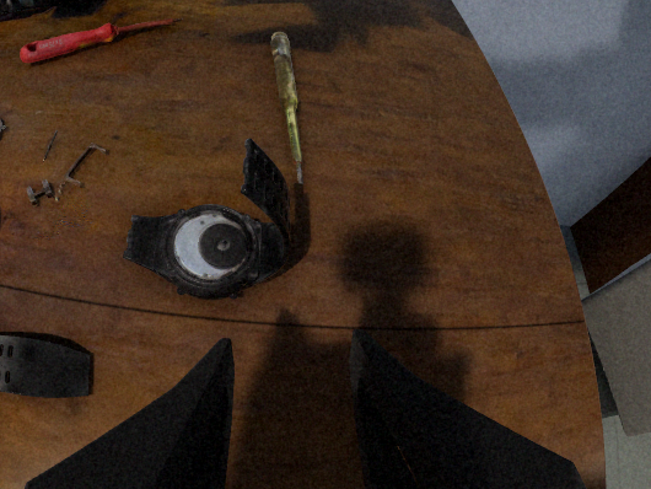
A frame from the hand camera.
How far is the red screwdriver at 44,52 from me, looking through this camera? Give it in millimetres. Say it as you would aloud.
Two hundred thirteen millimetres.
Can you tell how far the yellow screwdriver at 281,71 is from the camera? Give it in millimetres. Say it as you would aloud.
Two hundred fifty-one millimetres.
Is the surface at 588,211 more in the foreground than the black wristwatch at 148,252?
No.
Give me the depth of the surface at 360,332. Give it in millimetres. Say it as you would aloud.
One hundred seven millimetres.
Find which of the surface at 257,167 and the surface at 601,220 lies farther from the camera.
The surface at 601,220.
